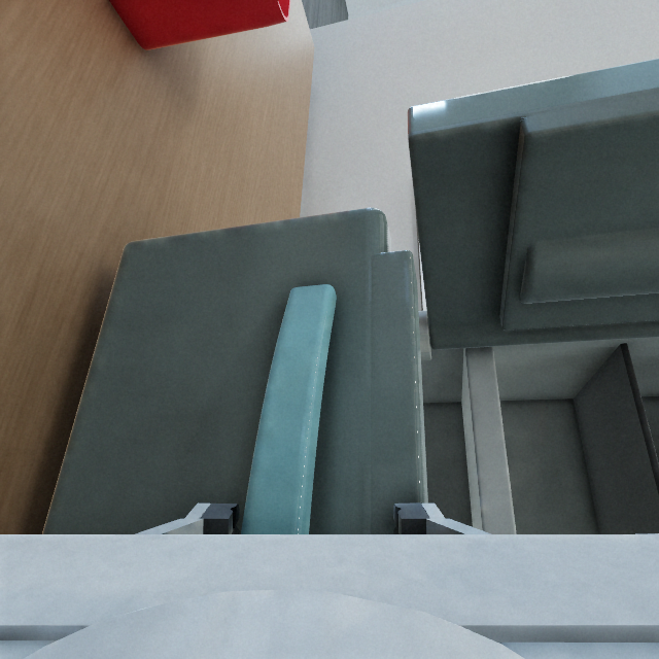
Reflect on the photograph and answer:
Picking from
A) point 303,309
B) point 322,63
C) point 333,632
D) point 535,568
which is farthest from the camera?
point 322,63

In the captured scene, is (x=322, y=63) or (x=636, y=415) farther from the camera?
(x=322, y=63)

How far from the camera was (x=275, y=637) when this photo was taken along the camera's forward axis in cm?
3.2

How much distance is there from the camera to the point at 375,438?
178 millimetres

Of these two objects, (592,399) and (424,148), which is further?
(592,399)

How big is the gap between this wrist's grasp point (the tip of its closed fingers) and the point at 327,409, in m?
0.046

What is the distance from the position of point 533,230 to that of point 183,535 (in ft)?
0.701

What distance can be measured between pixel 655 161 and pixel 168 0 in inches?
12.56

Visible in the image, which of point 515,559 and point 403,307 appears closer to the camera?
point 515,559

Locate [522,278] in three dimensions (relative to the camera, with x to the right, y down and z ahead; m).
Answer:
(0.114, -0.030, 0.258)

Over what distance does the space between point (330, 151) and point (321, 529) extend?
0.773 metres

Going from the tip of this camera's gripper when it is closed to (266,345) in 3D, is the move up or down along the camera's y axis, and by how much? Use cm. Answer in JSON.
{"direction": "up", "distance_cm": 6.3}

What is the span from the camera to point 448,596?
82 mm

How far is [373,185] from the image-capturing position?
762 millimetres

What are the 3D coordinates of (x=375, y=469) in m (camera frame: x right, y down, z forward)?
(0.018, 0.055, 0.173)

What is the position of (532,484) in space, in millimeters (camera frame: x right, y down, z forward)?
(214, 163, 460)

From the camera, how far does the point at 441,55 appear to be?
0.856m

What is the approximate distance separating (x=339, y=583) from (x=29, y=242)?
238 mm

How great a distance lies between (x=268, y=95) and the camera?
61.5cm

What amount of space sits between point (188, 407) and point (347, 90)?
860 millimetres

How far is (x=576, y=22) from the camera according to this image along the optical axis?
2.631 ft

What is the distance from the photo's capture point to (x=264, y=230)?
0.241 metres

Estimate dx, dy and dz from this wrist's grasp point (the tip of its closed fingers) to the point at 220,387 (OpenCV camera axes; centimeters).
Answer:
(-4.7, -4.4, 4.6)

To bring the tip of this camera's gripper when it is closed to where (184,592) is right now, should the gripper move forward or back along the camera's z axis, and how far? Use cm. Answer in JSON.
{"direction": "back", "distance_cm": 7.7}

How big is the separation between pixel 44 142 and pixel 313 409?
0.727 feet

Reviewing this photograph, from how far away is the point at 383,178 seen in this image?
76.3 cm

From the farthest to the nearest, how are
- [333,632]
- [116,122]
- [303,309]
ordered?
[116,122] → [303,309] → [333,632]
